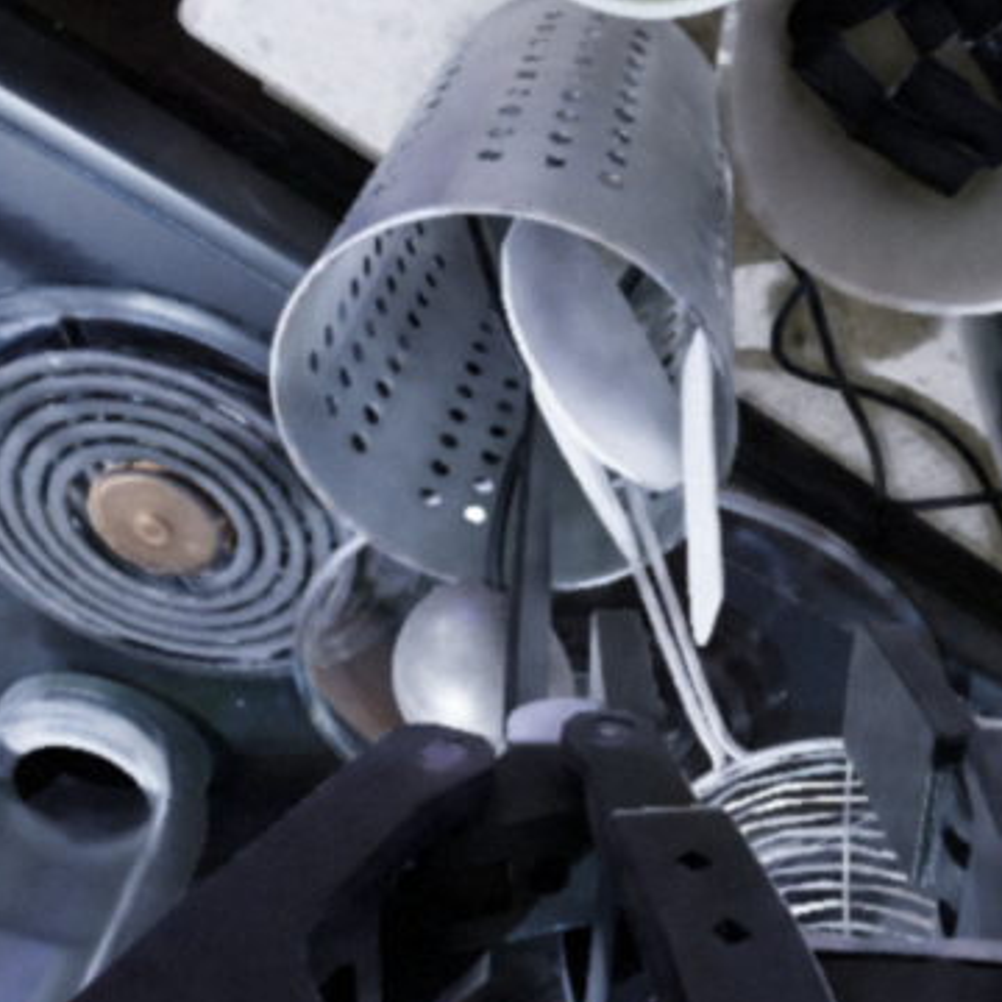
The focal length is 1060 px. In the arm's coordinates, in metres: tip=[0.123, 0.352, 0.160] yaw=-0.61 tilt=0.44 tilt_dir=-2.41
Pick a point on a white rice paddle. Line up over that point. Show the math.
White rice paddle: at (619, 371)
Where the gripper would land: (735, 160)
Offset right in the image ≈ -0.028 m
Offset up in the image ≈ -0.035 m
Image right, in the arm's axes = (cos(yaw), sin(yaw)) = (cos(-0.61), sin(-0.61)) = (0.820, -0.573)
Image up, in the arm's axes = (-sin(yaw), cos(yaw)) = (0.573, 0.820)
Move = offset right × image right + offset up × image up = -0.028 × (0.820, -0.573) + (-0.035) × (0.573, 0.820) = (-0.043, -0.013) m
New position = tip + move = (0.123, 0.352) + (-0.043, -0.013) = (0.080, 0.339) m
Distance to move = √((-0.043)² + (-0.013)²) = 0.045 m
Already lined up (within 0.02 m)? 0.045 ≥ 0.02, so no
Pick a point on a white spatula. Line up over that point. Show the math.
White spatula: at (697, 569)
Where the gripper would land: (735, 160)
Offset right in the image ≈ -0.004 m
Offset up in the image ≈ -0.042 m
Image right, in the arm's axes = (cos(yaw), sin(yaw)) = (cos(-0.61), sin(-0.61)) = (0.820, -0.573)
Image up, in the arm's axes = (-sin(yaw), cos(yaw)) = (0.573, 0.820)
Move = offset right × image right + offset up × image up = -0.004 × (0.820, -0.573) + (-0.042) × (0.573, 0.820) = (-0.027, -0.032) m
New position = tip + move = (0.123, 0.352) + (-0.027, -0.032) = (0.096, 0.320) m
Distance to move = √((-0.027)² + (-0.032)²) = 0.042 m
Already lined up (within 0.02 m)? 0.042 ≥ 0.02, so no
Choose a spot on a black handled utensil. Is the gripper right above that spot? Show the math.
Black handled utensil: at (530, 672)
Where the gripper would land: (735, 160)
Offset right in the image ≈ -0.040 m
Offset up in the image ≈ -0.070 m
Image right, in the arm's axes = (cos(yaw), sin(yaw)) = (cos(-0.61), sin(-0.61)) = (0.820, -0.573)
Image up, in the arm's axes = (-sin(yaw), cos(yaw)) = (0.573, 0.820)
Move = offset right × image right + offset up × image up = -0.040 × (0.820, -0.573) + (-0.070) × (0.573, 0.820) = (-0.073, -0.034) m
New position = tip + move = (0.123, 0.352) + (-0.073, -0.034) = (0.050, 0.318) m
Distance to move = √((-0.073)² + (-0.034)²) = 0.081 m
Lined up (within 0.02 m)? 0.081 ≥ 0.02, so no
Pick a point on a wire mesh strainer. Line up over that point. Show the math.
Wire mesh strainer: at (716, 777)
Where the gripper would land: (735, 160)
Offset right in the image ≈ 0.008 m
Offset up in the image ≈ -0.097 m
Image right, in the arm's axes = (cos(yaw), sin(yaw)) = (cos(-0.61), sin(-0.61)) = (0.820, -0.573)
Image up, in the arm's axes = (-sin(yaw), cos(yaw)) = (0.573, 0.820)
Move = offset right × image right + offset up × image up = 0.008 × (0.820, -0.573) + (-0.097) × (0.573, 0.820) = (-0.049, -0.084) m
New position = tip + move = (0.123, 0.352) + (-0.049, -0.084) = (0.074, 0.268) m
Distance to move = √((-0.049)² + (-0.084)²) = 0.097 m
Already lined up (within 0.02 m)? 0.097 ≥ 0.02, so no
